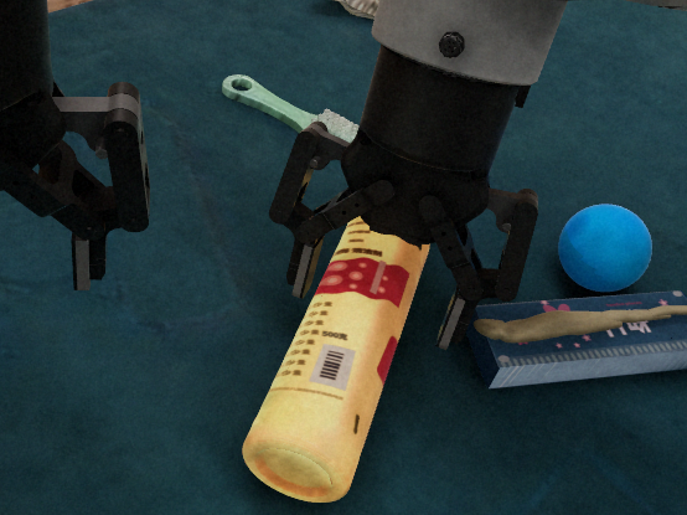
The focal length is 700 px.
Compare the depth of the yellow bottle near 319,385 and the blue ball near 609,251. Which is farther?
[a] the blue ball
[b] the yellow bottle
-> a
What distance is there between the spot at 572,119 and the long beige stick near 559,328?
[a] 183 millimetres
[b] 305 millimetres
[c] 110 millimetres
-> b
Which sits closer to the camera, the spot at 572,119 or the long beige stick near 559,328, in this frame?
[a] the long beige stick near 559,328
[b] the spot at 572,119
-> a
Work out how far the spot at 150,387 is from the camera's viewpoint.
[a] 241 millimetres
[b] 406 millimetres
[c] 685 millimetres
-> b
